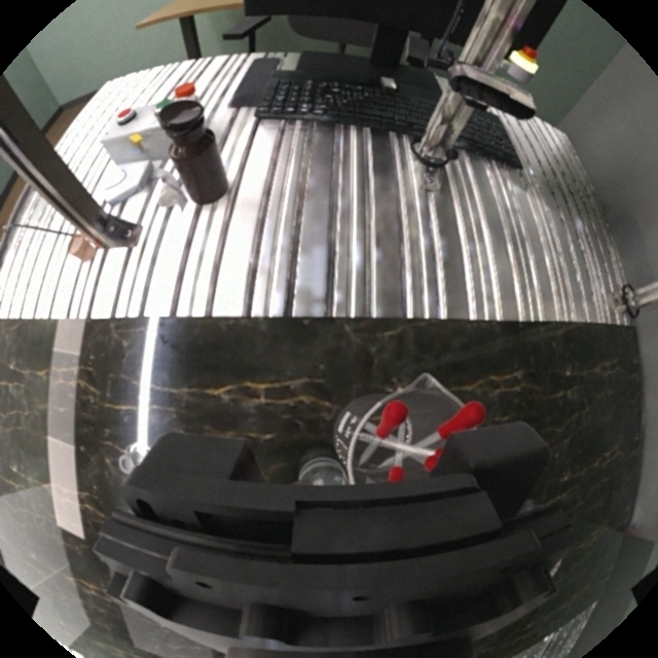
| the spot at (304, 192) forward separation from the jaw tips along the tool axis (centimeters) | 25.1 |
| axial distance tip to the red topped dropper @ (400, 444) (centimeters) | 3.5 |
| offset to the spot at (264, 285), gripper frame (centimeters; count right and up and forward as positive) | (-7.0, 7.6, 16.9) |
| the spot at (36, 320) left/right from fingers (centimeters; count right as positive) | -39.7 |
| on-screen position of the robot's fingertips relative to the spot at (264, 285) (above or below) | below |
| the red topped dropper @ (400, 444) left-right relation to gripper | right |
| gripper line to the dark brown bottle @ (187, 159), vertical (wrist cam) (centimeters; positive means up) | 20.8 |
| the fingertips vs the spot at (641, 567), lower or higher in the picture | higher |
